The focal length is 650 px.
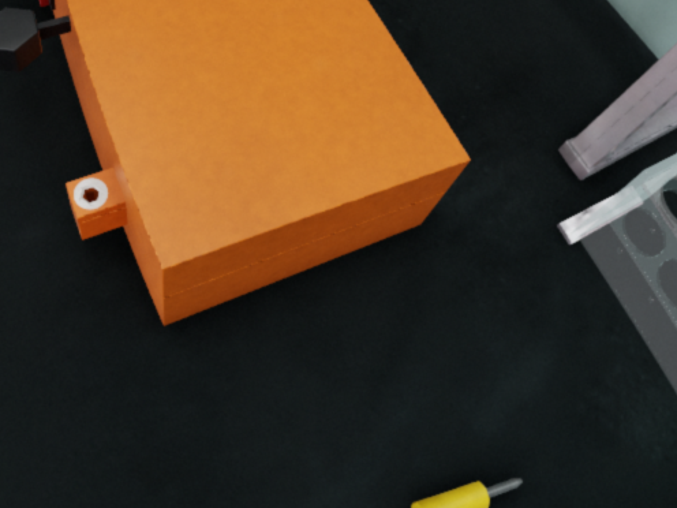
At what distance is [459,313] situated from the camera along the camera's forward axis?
32.9 centimetres

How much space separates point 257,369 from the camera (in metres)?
0.292

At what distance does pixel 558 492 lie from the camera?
29.9 centimetres

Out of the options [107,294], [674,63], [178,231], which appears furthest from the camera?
[674,63]

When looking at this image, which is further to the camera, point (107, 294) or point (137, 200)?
point (107, 294)

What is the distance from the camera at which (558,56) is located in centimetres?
43.6

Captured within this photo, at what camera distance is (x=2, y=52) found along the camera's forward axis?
0.257 meters

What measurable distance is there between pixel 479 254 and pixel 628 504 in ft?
0.524

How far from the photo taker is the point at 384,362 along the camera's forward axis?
0.308 m

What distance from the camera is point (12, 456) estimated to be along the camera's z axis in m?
0.248

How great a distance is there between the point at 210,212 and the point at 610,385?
234 millimetres

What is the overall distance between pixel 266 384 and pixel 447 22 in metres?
0.273

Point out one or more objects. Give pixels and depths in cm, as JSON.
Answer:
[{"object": "case", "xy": [205, 165], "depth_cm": 25.2}]

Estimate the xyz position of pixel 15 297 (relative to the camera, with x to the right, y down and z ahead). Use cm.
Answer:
(-14.9, 2.1, 27.6)

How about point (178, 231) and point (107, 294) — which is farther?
point (107, 294)

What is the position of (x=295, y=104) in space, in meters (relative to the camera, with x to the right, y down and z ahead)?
(-0.019, -0.064, 0.275)

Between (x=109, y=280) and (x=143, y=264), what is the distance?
28mm

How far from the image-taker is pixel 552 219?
370mm
